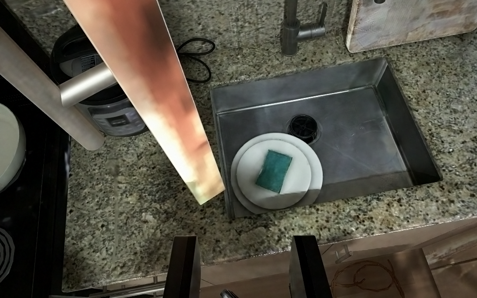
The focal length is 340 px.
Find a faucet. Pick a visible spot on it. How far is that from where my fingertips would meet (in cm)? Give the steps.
Where the fingertips would meet: pixel (245, 254), depth ≈ 12.2 cm
Faucet: pixel (291, 49), depth ≈ 96.3 cm
Ahead = object depth - fingertip depth = 96.3 - 12.2 = 84.1 cm
Right of the fingertips ≈ 14.9 cm
Down from the fingertips ≈ -32.4 cm
Straight-line distance = sqrt(ahead^2 + right^2 + down^2) = sqrt(84.1^2 + 14.9^2 + (-32.4)^2) = 91.3 cm
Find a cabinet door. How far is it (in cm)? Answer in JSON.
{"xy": [137, 64], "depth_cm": 9.3}
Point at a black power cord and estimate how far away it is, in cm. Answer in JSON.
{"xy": [189, 54], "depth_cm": 100.7}
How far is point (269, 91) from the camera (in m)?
1.046
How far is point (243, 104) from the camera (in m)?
1.091
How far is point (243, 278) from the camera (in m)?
1.379
